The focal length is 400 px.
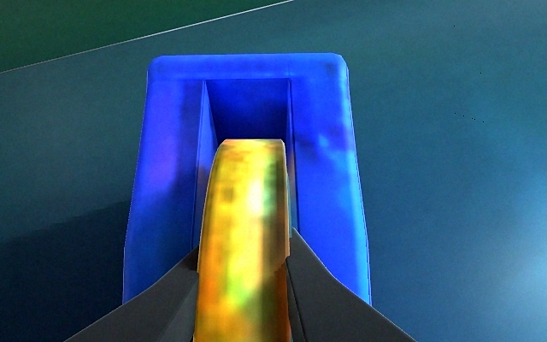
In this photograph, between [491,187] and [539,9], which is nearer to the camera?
[491,187]

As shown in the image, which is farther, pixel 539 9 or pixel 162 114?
pixel 539 9

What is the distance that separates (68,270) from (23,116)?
0.118m

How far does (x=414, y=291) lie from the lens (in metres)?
0.193

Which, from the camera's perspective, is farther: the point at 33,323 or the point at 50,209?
the point at 50,209

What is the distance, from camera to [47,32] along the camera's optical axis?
0.305 metres

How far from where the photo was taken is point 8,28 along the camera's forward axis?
0.307m

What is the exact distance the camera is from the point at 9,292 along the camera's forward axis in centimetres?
19.4

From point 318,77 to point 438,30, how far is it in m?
0.213

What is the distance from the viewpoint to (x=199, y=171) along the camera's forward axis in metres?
0.125

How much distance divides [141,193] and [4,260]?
134mm

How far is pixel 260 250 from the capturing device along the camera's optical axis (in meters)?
0.076

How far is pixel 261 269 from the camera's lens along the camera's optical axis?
2.92 inches

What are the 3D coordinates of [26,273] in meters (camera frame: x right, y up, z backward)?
(-0.124, -0.051, -0.199)

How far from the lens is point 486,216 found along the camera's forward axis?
0.216 meters

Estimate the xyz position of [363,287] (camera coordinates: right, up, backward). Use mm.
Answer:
(25, -33, -112)

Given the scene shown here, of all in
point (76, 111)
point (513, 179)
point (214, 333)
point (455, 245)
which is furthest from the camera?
point (76, 111)

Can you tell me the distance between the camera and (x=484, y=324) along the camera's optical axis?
18.5cm

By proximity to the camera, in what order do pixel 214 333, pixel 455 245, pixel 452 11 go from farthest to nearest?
pixel 452 11
pixel 455 245
pixel 214 333

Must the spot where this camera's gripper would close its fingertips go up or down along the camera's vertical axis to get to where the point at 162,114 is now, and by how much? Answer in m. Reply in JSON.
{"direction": "up", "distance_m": 0.039}

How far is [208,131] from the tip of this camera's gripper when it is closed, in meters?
0.056

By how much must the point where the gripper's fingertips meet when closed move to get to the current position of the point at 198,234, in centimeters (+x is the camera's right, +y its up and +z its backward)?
(-1.7, 0.1, -1.7)

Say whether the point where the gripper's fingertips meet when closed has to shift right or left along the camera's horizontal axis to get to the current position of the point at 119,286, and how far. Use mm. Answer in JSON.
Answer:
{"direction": "left", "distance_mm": 70}

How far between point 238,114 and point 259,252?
88 mm

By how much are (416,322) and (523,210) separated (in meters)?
0.092

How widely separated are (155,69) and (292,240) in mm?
88

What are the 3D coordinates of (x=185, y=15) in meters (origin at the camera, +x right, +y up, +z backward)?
(-0.070, 0.123, -0.316)
